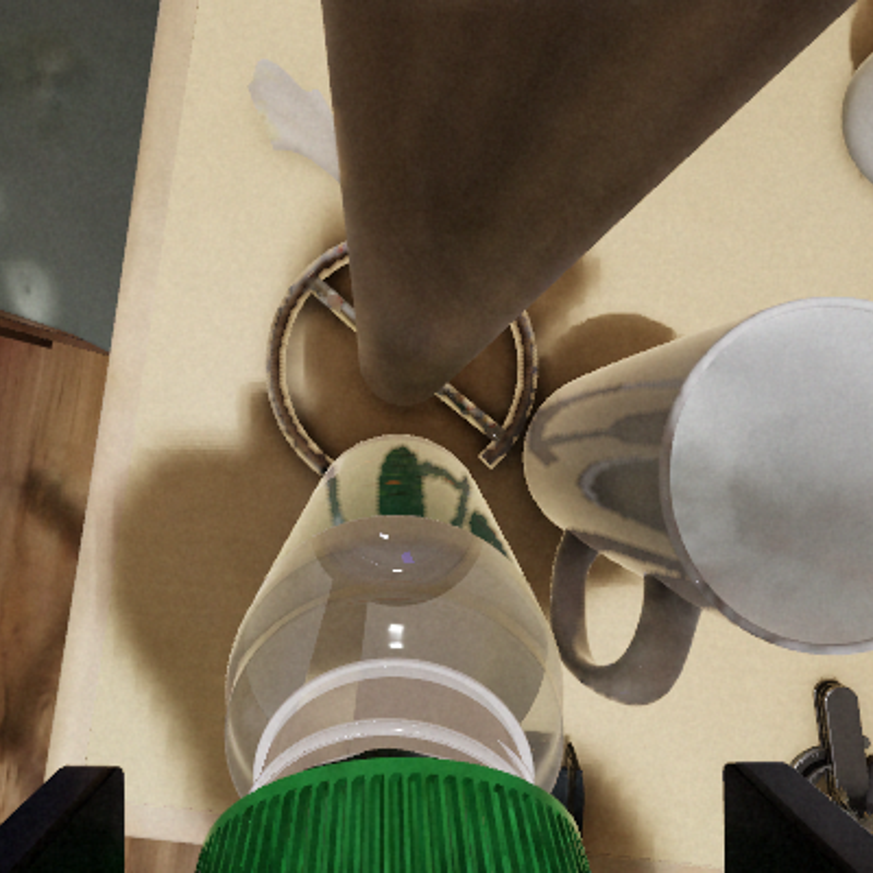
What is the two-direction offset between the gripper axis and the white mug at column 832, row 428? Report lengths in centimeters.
To line the gripper up with the white mug at column 832, row 428 in its own frame, it should move 14.1 centimeters right and 5.4 centimeters up.
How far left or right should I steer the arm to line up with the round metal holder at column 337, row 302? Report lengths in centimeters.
3.3 centimeters left to line up with the round metal holder at column 337, row 302.
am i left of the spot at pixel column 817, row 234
Yes
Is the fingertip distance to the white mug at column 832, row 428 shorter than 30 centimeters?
Yes
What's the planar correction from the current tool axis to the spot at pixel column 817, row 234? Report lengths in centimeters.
To line the gripper up with the spot at pixel column 817, row 234 in its own frame, it should move 22.0 centimeters right and 16.1 centimeters up.
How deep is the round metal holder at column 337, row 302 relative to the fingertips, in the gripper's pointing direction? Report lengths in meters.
Still 0.149 meters.
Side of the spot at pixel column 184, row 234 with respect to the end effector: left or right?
For the spot at pixel column 184, row 234, it's left.
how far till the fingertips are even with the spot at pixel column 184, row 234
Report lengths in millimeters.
Looks like 158 millimeters.
